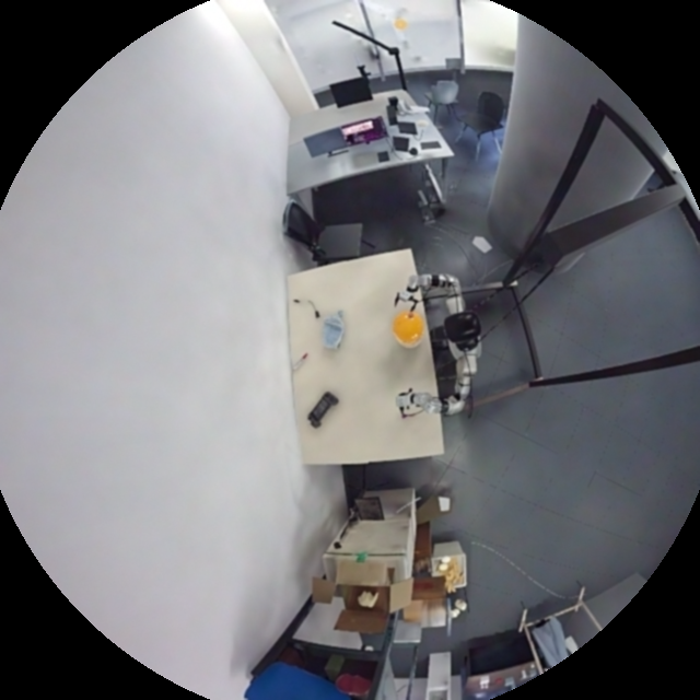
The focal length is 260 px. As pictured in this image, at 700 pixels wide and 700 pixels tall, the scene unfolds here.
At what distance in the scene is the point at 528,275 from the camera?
6.474 feet

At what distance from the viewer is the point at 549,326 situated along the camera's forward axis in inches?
72.95

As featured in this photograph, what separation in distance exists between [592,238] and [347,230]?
1978 millimetres

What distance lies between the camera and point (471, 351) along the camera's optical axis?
0.999m

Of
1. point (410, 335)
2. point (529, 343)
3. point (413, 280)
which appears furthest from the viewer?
point (529, 343)

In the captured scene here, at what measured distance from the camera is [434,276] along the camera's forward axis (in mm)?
1217

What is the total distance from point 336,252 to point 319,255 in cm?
13.7

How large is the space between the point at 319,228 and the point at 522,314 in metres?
1.861

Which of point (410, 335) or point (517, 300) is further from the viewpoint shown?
point (517, 300)

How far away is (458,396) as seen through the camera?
1.075m

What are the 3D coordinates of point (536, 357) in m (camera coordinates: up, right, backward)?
(-0.058, 1.521, -1.740)

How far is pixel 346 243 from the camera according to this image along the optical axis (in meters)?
1.989

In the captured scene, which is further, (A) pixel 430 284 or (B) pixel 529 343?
(B) pixel 529 343

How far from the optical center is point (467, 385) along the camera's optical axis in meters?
1.032

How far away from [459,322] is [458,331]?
35 millimetres

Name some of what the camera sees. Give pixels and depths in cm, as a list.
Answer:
- dark gray game controller (326, 398): 142.3 cm
- light blue cloth (331, 333): 149.0 cm

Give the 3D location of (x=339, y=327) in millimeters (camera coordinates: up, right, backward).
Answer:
(128, -59, -1479)

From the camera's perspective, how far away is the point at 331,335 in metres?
1.480
